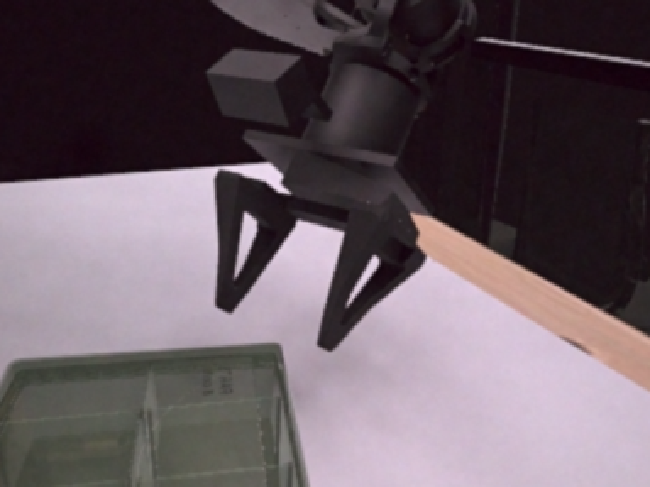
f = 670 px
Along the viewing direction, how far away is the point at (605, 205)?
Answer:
164.5 cm
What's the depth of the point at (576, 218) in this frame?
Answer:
174.5 cm
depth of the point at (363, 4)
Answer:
39.7 cm
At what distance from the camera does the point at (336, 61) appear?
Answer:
39.4 cm
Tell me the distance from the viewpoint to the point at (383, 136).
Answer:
37.2 cm
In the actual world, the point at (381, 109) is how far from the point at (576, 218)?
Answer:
151.2 cm
